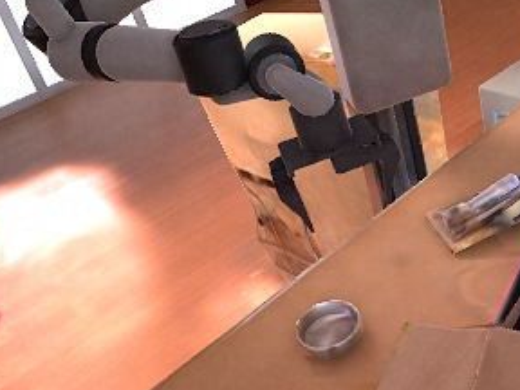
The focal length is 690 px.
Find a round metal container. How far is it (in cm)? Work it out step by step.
Location: (320, 327)
Opposite edges: (299, 344), (358, 314)
Apparent size = √((358 − 299)² + (344 − 314)²) = 66 px
True size ≈ 8.0 cm
Distance from the camera = focal length × true size ÷ apparent size = 690 × 8.0 ÷ 66 = 83.6 cm
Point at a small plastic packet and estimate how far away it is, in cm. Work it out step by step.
Location: (499, 197)
Opposite edges: (484, 189), (504, 229)
Apparent size = √((504 − 484)² + (229 − 189)²) = 45 px
True size ≈ 5.9 cm
Distance from the camera = focal length × true size ÷ apparent size = 690 × 5.9 ÷ 45 = 90.5 cm
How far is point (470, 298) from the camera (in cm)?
84.0
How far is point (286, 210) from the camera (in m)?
1.783
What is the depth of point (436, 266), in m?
0.905
